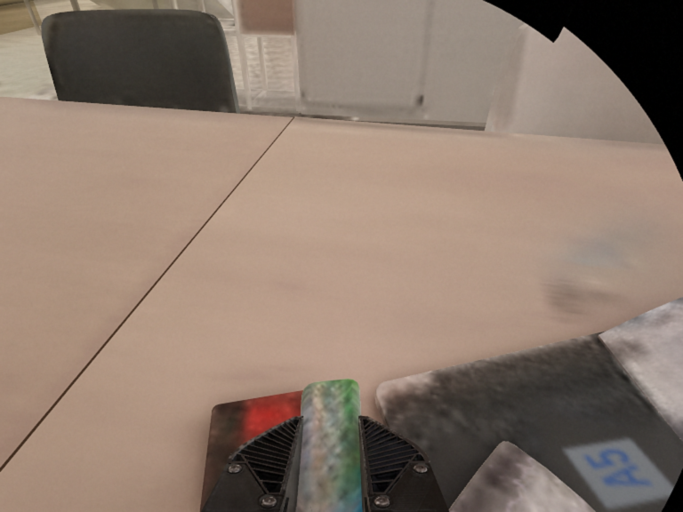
The nearer to the camera, of the spot at pixel (476, 482) and the spot at pixel (515, 66), is the spot at pixel (476, 482).
Measured from the camera, the spot at pixel (554, 99) is 29 in away.
In camera coordinates, the spot at pixel (505, 363) has a depth of 11 in.
The estimated depth of the spot at pixel (542, 353) from the camera is 12 in.
The estimated depth of the spot at pixel (629, 364) from the camera is 11 in.
Seen from the camera, the spot at pixel (95, 26) lies at a depth of 42 in.
A straight line from the spot at pixel (629, 364) to the spot at pixel (554, 99) would be 24 in long.
